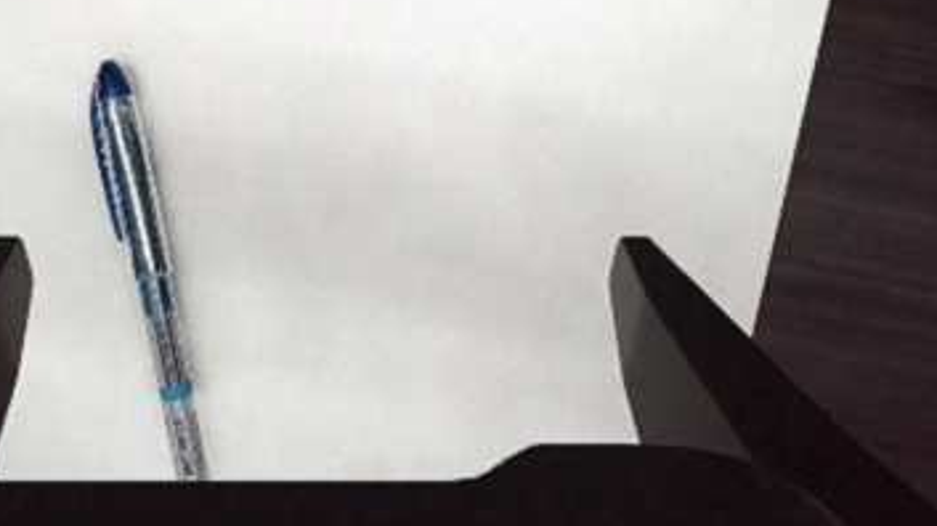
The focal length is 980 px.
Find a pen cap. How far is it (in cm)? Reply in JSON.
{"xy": [126, 192], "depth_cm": 28.2}
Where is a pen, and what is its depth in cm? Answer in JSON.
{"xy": [173, 367], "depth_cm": 29.1}
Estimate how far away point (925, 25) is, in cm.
92.3
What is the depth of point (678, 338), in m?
0.12
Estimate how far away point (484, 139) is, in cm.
28.9
